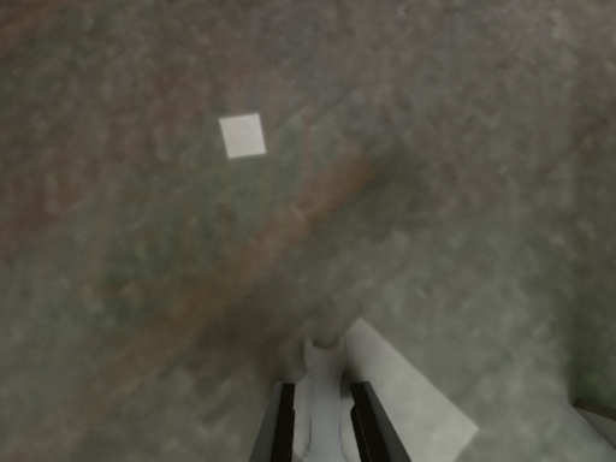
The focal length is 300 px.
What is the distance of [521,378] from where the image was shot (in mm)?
201

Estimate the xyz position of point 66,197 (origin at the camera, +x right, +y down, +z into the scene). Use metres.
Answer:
(-0.179, -0.025, 0.222)

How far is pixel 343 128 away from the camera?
23.6 centimetres

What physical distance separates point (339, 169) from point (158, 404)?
205 millimetres

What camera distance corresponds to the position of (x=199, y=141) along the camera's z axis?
232 mm

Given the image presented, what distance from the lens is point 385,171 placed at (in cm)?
22.9

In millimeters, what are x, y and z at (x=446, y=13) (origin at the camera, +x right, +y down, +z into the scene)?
(120, -187, 258)

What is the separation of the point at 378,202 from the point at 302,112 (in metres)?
0.09

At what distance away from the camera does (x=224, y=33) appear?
0.825 feet

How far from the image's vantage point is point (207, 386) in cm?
19.8

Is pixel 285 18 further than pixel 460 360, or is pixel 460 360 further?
pixel 285 18

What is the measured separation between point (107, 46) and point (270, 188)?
184 millimetres

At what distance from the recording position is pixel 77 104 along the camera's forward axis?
0.24 meters

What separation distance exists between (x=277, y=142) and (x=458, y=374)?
0.21 m

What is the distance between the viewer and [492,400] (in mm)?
198

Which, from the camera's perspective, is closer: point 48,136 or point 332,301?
point 332,301

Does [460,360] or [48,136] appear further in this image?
[48,136]
